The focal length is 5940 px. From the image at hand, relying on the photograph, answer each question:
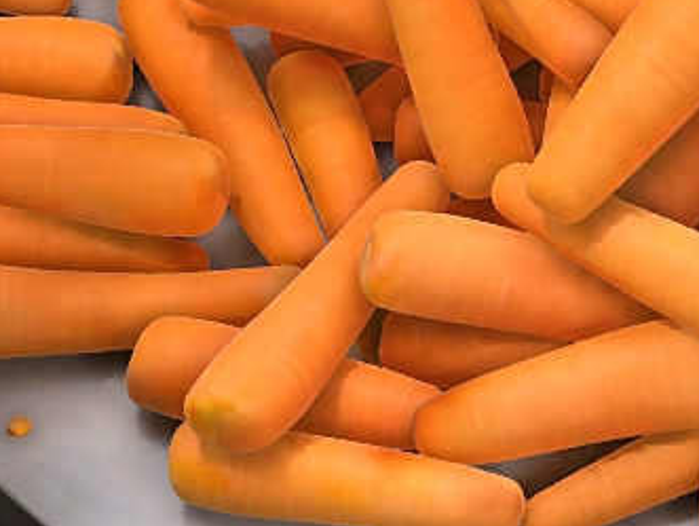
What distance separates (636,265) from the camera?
260.1cm

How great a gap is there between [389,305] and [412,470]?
0.076 metres

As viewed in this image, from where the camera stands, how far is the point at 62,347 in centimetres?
268.2

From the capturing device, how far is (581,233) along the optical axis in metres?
2.619

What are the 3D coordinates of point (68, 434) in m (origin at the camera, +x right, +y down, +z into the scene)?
(-0.126, 0.077, 2.678)

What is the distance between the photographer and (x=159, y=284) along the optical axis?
2681mm

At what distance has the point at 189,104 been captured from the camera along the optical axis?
2.736m

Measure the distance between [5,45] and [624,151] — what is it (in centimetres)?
32.8

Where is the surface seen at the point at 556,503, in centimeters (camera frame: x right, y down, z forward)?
(9.1, 10.5, 260.4)

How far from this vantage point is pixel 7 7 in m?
2.800

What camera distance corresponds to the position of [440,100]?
265.9 cm

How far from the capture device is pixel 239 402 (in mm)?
2584

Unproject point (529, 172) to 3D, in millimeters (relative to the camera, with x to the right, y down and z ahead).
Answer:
(79, -40, 2607)

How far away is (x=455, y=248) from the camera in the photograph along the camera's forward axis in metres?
2.618
